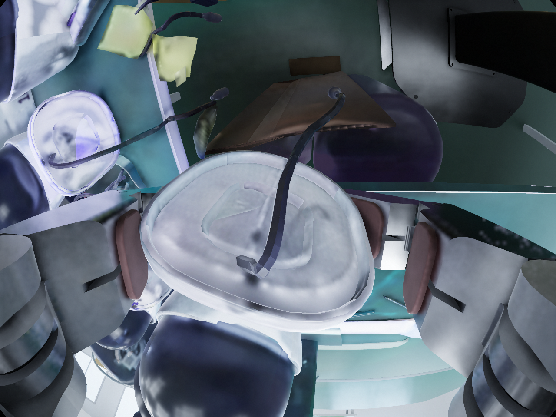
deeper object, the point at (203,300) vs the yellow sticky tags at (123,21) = The yellow sticky tags at (123,21).
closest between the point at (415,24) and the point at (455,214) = The point at (455,214).
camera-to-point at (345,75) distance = 61.6 cm.
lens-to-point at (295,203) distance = 12.3 cm.
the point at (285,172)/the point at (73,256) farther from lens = The point at (285,172).
